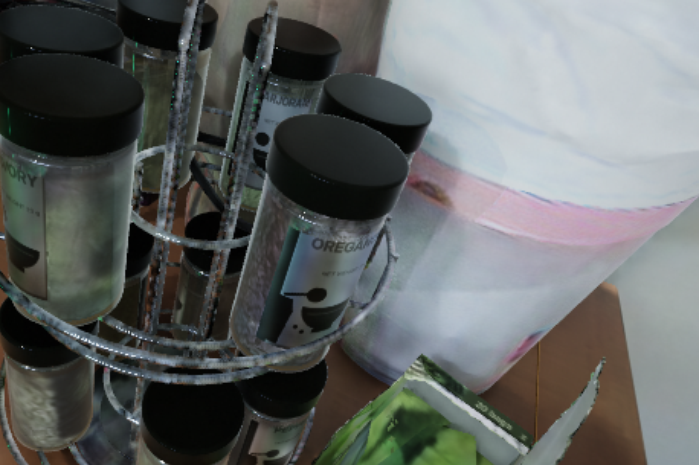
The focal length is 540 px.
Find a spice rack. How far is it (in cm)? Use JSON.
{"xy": [119, 452], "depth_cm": 30.9}
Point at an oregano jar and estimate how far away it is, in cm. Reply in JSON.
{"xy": [313, 205], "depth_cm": 16.1}
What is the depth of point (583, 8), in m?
0.20
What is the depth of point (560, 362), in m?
0.46
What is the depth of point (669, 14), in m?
0.19
